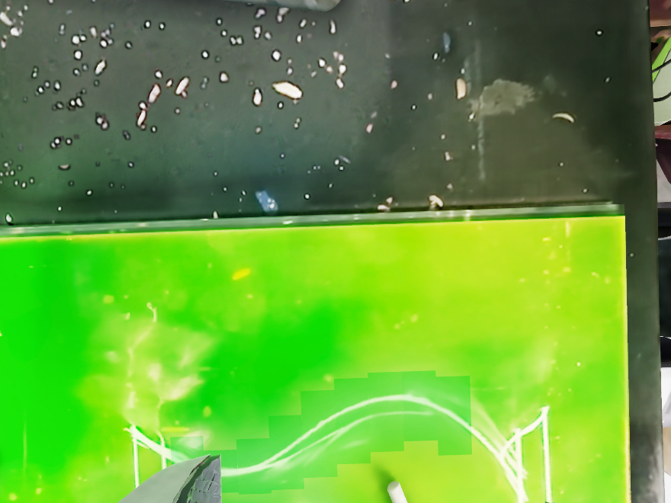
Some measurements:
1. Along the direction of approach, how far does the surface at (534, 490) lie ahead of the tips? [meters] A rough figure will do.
It's 0.04 meters.
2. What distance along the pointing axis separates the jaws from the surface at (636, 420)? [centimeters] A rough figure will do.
The surface at (636, 420) is 4 centimeters ahead.
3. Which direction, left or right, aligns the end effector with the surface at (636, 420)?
From what I can see, right.
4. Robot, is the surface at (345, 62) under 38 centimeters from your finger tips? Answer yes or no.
yes
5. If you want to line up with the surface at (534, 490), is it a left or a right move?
Right, as far as I can tell.
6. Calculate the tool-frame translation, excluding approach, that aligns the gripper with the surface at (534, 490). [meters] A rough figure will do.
It's 0.07 meters to the right and 0.02 meters down in the gripper's frame.
